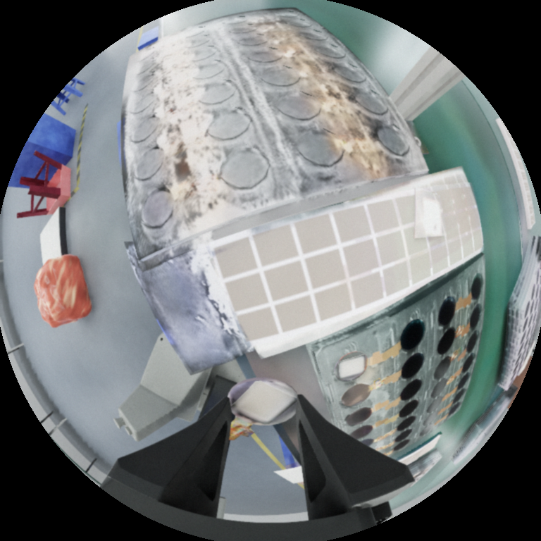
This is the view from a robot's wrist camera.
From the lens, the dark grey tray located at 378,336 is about 18 cm away.
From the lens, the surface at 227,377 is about 72 cm away.
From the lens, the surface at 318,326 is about 15 cm away.
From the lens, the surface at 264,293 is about 15 cm away.
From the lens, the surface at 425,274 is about 14 cm away.
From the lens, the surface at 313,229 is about 14 cm away.
